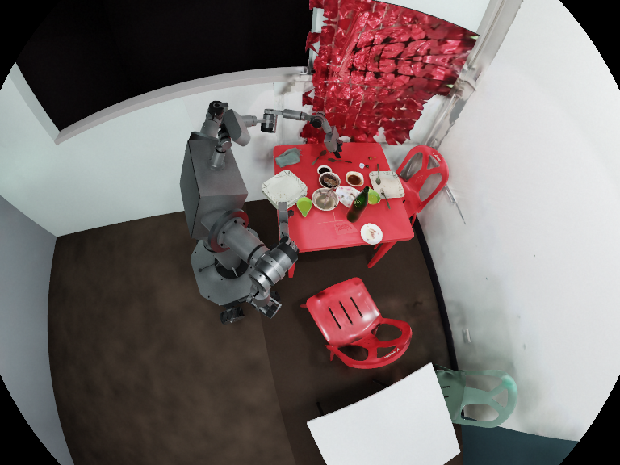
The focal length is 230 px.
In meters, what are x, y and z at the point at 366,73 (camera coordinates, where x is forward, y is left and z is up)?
(1.047, -0.304, 0.859)

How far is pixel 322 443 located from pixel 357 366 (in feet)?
1.447

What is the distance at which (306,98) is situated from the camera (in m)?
1.211

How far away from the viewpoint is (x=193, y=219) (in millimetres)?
744

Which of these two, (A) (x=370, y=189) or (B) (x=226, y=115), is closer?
(B) (x=226, y=115)

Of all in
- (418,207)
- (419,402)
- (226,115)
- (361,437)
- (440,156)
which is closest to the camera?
(226,115)

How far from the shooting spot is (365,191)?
1.064 m

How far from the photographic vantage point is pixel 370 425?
33.21 inches

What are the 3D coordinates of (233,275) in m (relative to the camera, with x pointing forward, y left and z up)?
(1.494, 0.509, -0.288)

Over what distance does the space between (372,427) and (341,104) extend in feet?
5.762

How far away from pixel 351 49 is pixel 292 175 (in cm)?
78.6

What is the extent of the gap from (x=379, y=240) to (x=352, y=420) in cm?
95.5

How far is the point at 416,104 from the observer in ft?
4.241

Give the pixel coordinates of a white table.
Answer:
[368,437]

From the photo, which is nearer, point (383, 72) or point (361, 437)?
point (361, 437)

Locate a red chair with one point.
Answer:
[344, 293]

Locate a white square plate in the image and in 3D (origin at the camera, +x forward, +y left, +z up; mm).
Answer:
(284, 185), at (1336, 147, 273)

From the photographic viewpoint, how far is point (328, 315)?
1.368 m

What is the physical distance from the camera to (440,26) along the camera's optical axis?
75.9 cm

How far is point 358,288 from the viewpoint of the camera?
1451mm
